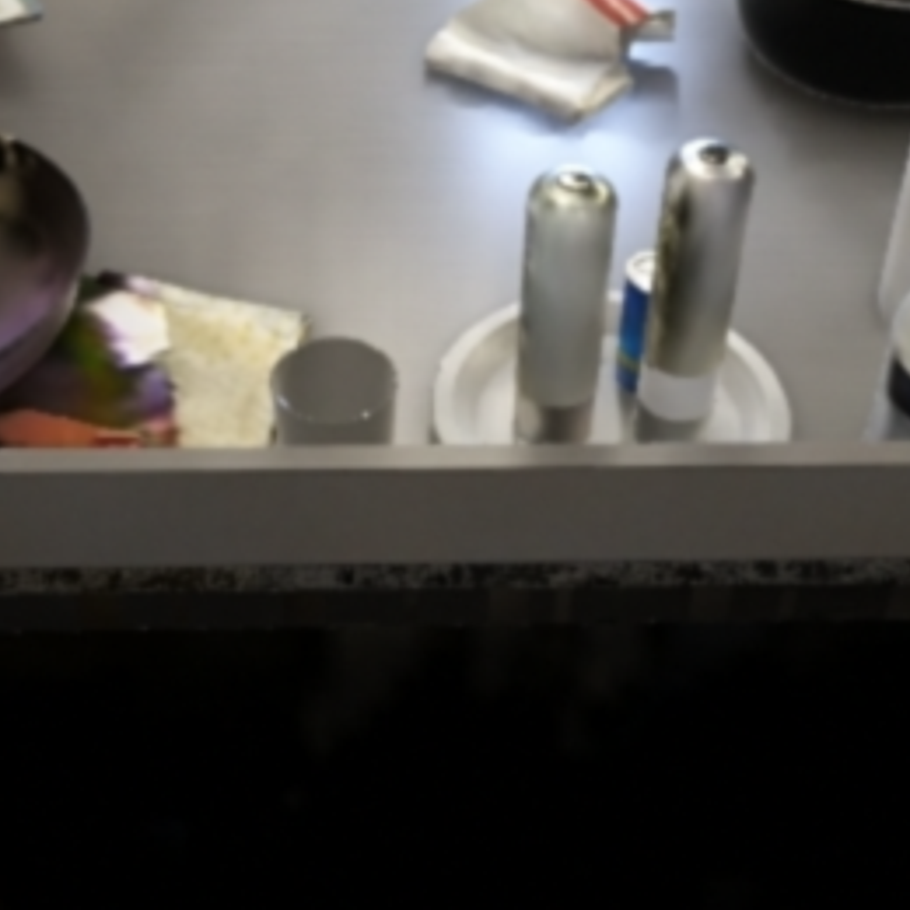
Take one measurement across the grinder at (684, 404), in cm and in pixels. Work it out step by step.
Physical size ≈ 4.7 cm
Opposite edges: (637, 398), (713, 408)
Size in the image = √((713 - 637)² + (408 - 398)²) = 77 px
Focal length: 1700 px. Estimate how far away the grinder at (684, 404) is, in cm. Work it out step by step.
Distance from the camera = focal length × physical size / size in the image = 1700 × 4.7 / 77 = 103.8 cm
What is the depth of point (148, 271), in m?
1.20
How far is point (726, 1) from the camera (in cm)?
150.0
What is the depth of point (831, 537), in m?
1.01
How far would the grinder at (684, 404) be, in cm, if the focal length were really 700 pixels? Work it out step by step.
Distance from the camera = focal length × physical size / size in the image = 700 × 4.7 / 77 = 42.7 cm
